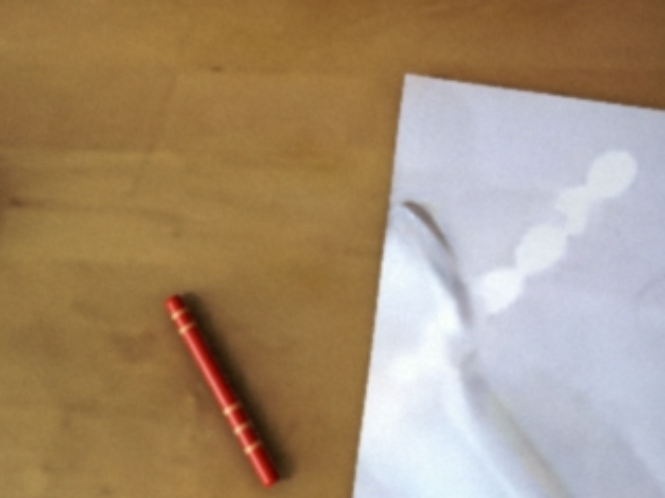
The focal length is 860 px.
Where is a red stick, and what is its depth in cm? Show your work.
Position in the image: (227, 393)
Opposite edges: (170, 297), (273, 482)
Span in pixels = √((273 - 170)² + (482 - 297)²) = 212 px
Physical span ≈ 8.4 cm
Distance from the camera = focal length × physical span / span in pixels = 860 × 8.4 / 212 = 34.1 cm
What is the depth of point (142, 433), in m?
0.347
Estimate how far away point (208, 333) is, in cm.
36.1
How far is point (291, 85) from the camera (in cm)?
39.9
